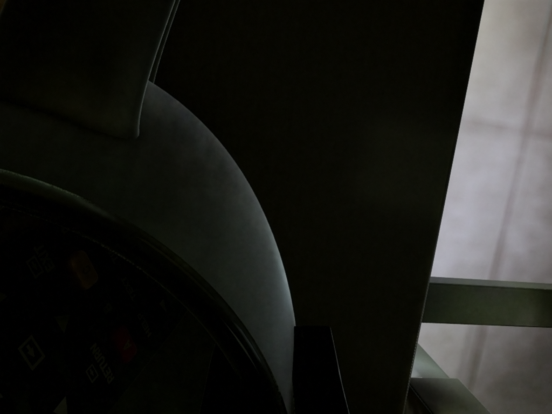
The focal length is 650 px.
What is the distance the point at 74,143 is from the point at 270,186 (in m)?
0.127

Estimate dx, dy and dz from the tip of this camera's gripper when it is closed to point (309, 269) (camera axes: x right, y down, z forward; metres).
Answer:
(0.011, -0.008, 0.104)

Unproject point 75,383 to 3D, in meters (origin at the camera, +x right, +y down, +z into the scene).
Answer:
(-0.036, 0.031, 0.115)

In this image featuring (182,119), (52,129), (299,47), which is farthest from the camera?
(299,47)

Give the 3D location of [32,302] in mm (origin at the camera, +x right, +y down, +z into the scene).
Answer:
(-41, 16, 110)

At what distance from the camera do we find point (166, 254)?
68 millimetres

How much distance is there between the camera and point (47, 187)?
0.064m

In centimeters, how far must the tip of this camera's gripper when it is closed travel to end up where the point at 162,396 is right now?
6.7

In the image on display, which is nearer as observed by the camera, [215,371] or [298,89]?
[215,371]

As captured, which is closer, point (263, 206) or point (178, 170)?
point (178, 170)

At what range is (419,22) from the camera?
19.6 centimetres

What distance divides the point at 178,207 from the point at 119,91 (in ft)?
0.054

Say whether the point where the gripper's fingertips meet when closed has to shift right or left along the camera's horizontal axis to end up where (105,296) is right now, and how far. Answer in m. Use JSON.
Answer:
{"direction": "left", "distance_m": 0.032}

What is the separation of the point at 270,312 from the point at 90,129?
0.033m

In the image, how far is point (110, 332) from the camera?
0.124 m

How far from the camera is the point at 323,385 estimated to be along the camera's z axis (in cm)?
8.4

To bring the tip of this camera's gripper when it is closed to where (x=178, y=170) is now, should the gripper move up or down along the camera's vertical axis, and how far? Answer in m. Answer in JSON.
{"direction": "up", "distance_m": 0.033}

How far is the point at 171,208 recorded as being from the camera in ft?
0.250

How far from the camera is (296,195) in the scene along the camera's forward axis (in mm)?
202

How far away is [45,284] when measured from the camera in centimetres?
11.3

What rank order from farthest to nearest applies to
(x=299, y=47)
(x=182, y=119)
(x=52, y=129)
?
(x=299, y=47), (x=182, y=119), (x=52, y=129)

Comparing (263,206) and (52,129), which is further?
(263,206)

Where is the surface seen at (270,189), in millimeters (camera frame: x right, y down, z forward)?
(-2, -5, 199)

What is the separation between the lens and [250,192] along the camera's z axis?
0.373ft

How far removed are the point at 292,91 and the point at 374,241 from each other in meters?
0.057

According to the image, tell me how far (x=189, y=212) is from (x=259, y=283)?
1.4 centimetres
